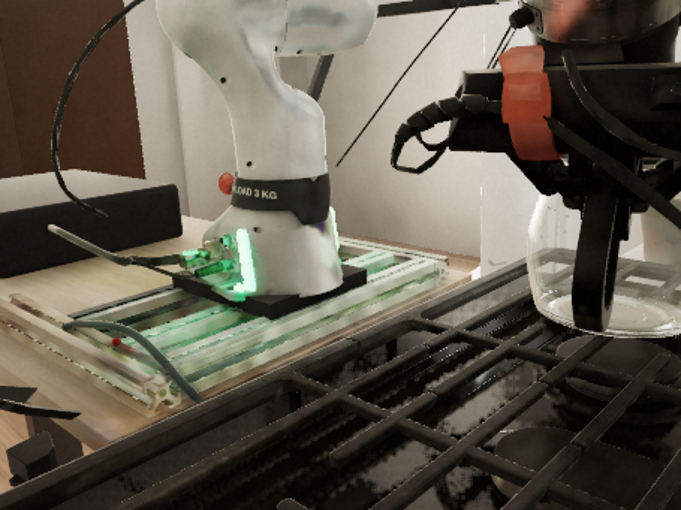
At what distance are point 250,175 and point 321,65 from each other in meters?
0.54

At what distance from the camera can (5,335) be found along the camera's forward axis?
819 mm

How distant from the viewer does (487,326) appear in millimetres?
639

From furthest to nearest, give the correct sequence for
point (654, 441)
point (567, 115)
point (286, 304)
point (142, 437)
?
point (286, 304) > point (654, 441) > point (142, 437) > point (567, 115)

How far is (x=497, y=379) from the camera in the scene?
22.94 inches

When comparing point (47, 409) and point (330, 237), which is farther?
point (330, 237)

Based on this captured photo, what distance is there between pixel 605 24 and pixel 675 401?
10.32 inches

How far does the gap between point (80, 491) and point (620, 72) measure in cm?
36.1

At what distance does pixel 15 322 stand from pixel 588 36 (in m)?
0.73

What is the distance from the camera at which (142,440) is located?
39.5 centimetres

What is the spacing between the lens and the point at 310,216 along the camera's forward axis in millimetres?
753

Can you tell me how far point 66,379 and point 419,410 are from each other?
0.44 meters

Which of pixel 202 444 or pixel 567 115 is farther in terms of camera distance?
pixel 202 444

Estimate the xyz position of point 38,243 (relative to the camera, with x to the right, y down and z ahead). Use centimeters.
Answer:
(-51.3, -2.0, 108.4)

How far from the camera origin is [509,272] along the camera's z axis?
0.70m

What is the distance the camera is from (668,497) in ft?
1.06

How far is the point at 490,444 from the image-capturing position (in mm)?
474

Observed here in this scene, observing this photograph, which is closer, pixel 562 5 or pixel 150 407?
pixel 562 5

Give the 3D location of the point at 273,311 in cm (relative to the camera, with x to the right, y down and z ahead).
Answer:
(-7.7, 6.6, 73.1)

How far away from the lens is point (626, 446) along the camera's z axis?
471 mm

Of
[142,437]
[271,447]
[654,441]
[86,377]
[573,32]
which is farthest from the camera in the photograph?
[86,377]

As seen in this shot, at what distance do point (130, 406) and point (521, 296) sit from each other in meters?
0.40

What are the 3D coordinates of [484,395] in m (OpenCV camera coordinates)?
(0.126, 0.124, 0.555)
